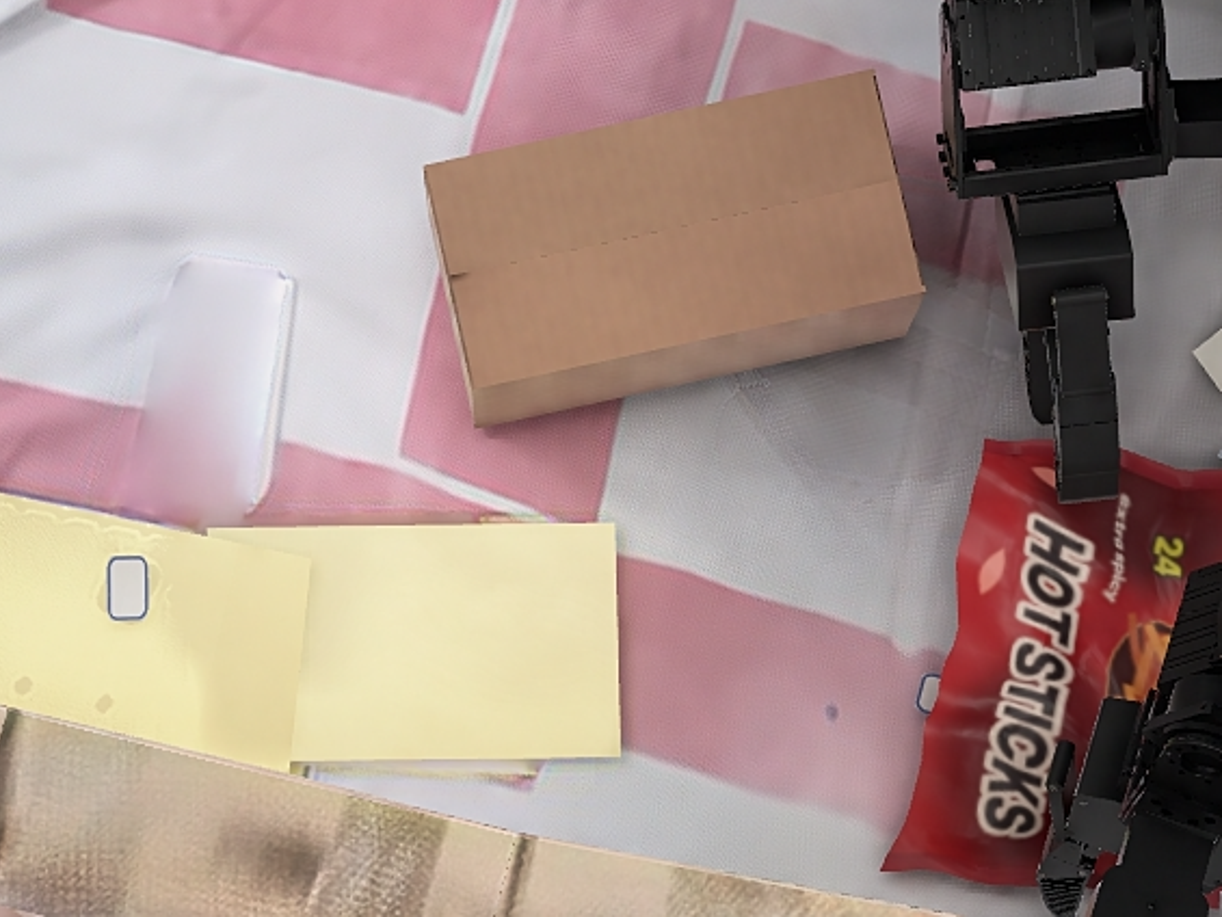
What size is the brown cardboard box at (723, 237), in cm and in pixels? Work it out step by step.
Actual span ≈ 21.4 cm
Opposite edges: (445, 298), (903, 198)
Span in the image = √((903 - 445)² + (298 - 198)²) = 469 px
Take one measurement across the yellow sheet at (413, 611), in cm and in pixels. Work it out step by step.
Actual span ≈ 11.1 cm
Opposite edges: (412, 525), (415, 758)
Span in the image = √((415 - 412)² + (758 - 525)²) = 233 px
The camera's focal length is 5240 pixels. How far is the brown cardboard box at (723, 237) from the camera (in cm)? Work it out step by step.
Depth = focal length × actual span / span in the image = 5240 × 21.4 / 469 = 239.1 cm
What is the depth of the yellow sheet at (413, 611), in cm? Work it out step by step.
Depth = focal length × actual span / span in the image = 5240 × 11.1 / 233 = 249.6 cm
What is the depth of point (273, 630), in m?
2.50
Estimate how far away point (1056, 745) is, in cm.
236.8
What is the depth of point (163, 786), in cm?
206.5
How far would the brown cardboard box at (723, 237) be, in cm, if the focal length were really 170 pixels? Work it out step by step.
Depth = focal length × actual span / span in the image = 170 × 21.4 / 469 = 7.8 cm
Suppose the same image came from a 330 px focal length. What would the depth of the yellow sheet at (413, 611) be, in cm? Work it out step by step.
Depth = focal length × actual span / span in the image = 330 × 11.1 / 233 = 15.7 cm
